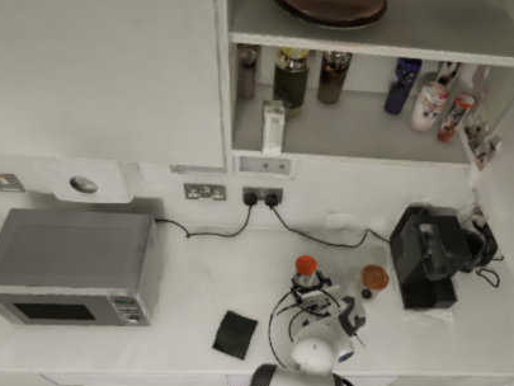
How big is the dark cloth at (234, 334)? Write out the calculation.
Real size ≈ 13.8 cm
Endpoints: (227, 354), (241, 316)
Size in pixels = sqrt((241 - 227)^2 + (354 - 316)^2) = 40 px
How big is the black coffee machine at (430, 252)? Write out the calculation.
Real size ≈ 34.9 cm
Endpoints: (430, 216), (430, 309)
Size in pixels = 309 - 216 = 93 px
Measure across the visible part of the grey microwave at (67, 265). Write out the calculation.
Real size ≈ 36.6 cm
Endpoints: (64, 324), (70, 211)
Size in pixels = sqrt((70 - 64)^2 + (324 - 211)^2) = 113 px
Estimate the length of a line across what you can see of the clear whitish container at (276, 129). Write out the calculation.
Real size ≈ 15.1 cm
Endpoints: (276, 85), (276, 155)
Size in pixels = 155 - 85 = 70 px
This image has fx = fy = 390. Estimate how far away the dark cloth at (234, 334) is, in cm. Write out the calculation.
Distance = focal length * real size / size in pixels = 390 * 13.8 / 40 = 134.6 cm
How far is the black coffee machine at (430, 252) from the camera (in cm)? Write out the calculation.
Distance = focal length * real size / size in pixels = 390 * 34.9 / 93 = 146.4 cm
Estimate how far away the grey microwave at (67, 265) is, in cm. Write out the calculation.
Distance = focal length * real size / size in pixels = 390 * 36.6 / 113 = 126.3 cm
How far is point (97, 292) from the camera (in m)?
1.086
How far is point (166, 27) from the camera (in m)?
0.608
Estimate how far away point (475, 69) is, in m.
0.906
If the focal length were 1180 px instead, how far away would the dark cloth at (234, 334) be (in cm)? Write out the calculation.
Distance = focal length * real size / size in pixels = 1180 * 13.8 / 40 = 407.1 cm
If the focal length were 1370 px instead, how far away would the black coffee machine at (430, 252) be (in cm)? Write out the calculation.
Distance = focal length * real size / size in pixels = 1370 * 34.9 / 93 = 514.1 cm
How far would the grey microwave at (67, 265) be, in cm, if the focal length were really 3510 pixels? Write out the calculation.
Distance = focal length * real size / size in pixels = 3510 * 36.6 / 113 = 1136.9 cm
